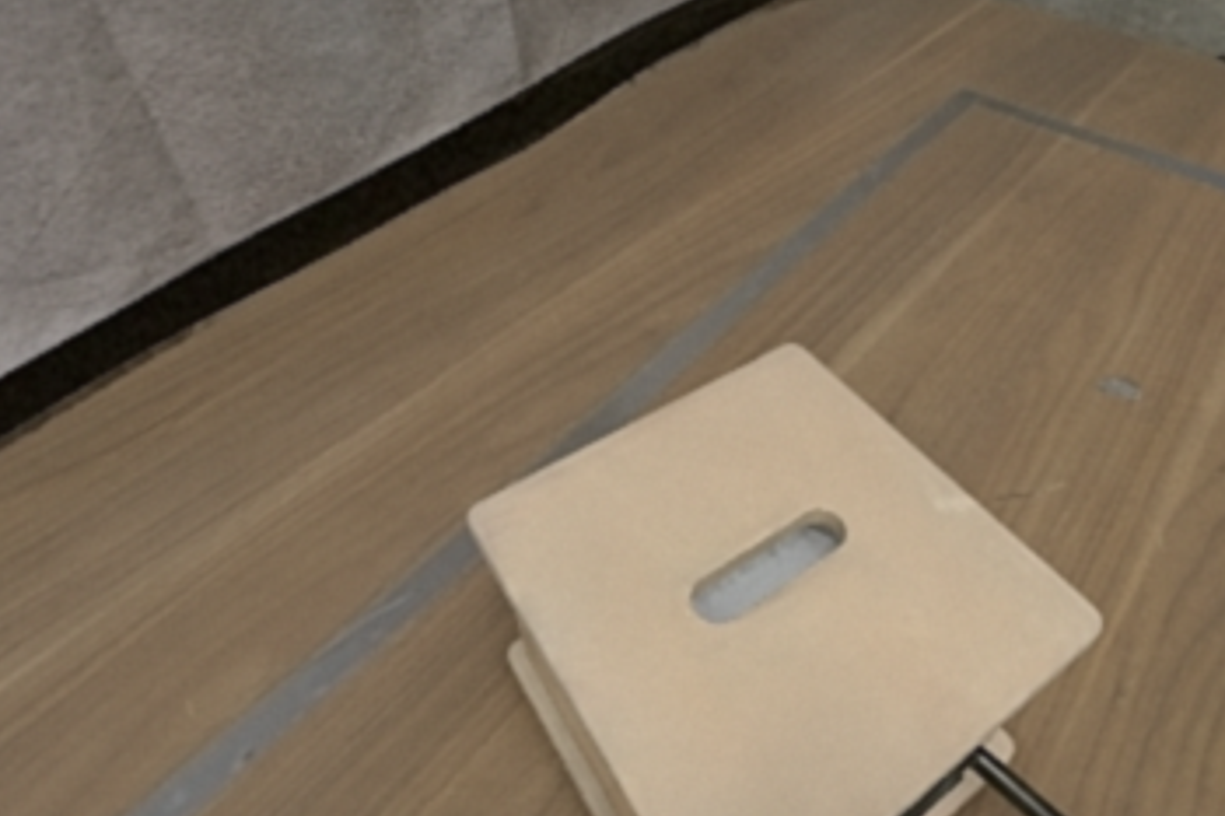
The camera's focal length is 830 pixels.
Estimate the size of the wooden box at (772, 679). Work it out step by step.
True span ≈ 14.8 cm
Endpoints: (564, 458), (900, 815)
Span in the image = √((900 − 564)² + (815 − 458)²) = 490 px
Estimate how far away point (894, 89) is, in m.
0.743
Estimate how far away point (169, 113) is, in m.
0.418
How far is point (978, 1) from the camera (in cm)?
89.0
